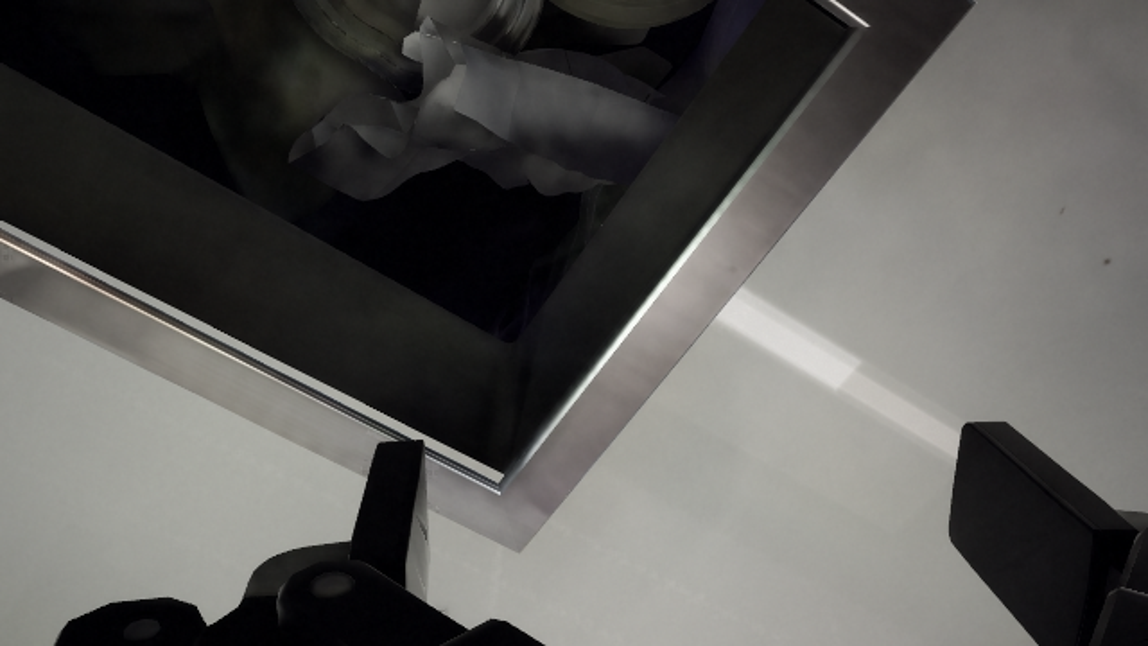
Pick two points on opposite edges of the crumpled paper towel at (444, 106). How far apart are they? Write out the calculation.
True span: about 13.6 cm
Edges: (332, 110), (649, 101)
Span in the image = sqrt((649 - 332)^2 + (110 - 101)^2) = 317 px
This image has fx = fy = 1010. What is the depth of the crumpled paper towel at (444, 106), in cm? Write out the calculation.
Distance = focal length * true span / span in the image = 1010 * 13.6 / 317 = 43.3 cm
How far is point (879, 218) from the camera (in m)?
0.244
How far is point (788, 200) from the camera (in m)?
0.241
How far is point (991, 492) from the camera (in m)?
0.152
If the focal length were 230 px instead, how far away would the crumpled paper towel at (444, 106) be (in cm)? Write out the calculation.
Distance = focal length * true span / span in the image = 230 * 13.6 / 317 = 9.9 cm
